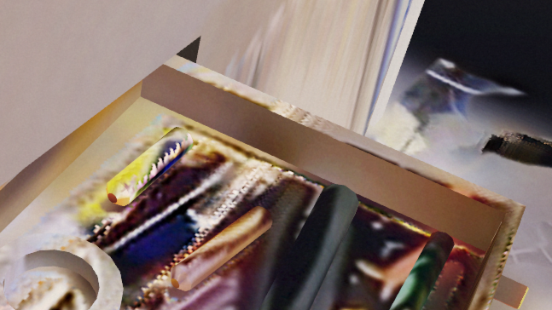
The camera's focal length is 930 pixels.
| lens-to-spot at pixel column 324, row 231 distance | 47 centimetres |
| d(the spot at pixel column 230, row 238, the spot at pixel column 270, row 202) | 5 centimetres |
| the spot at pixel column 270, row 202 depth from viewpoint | 51 centimetres |
